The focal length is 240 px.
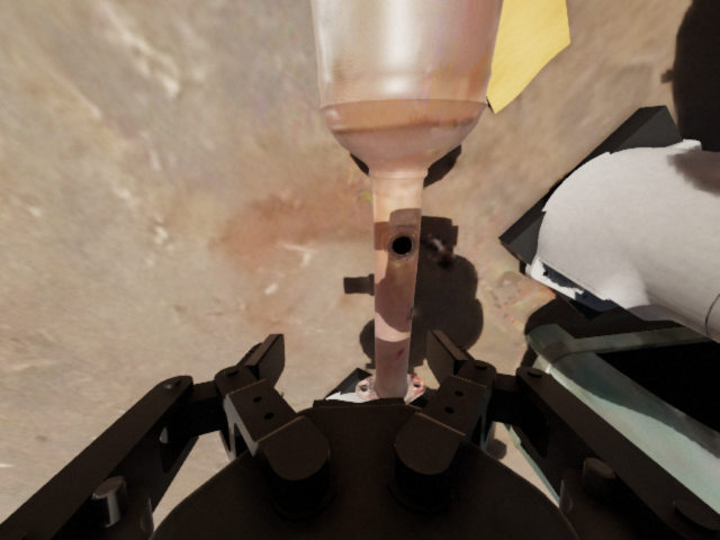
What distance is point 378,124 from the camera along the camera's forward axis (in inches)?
5.31

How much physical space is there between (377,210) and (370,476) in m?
0.177

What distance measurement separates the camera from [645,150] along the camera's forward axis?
22.4 cm

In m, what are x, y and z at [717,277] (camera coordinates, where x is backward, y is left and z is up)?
(-0.148, -0.225, -0.005)

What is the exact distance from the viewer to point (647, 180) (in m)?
0.196

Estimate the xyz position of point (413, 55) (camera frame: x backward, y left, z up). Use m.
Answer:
(-0.115, -0.026, 0.105)

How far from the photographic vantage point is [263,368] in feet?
0.352

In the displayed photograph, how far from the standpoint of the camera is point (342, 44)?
12.4cm

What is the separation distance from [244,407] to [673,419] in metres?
0.440

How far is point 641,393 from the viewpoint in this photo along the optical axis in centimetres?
28.1

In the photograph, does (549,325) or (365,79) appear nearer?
(365,79)

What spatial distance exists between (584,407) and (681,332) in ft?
1.551

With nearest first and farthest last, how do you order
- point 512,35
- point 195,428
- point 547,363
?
point 195,428
point 512,35
point 547,363

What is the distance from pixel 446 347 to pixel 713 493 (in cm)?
33.3

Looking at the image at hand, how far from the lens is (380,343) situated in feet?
0.900

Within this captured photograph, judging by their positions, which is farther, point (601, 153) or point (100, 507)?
point (601, 153)

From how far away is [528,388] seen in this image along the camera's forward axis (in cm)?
8.5

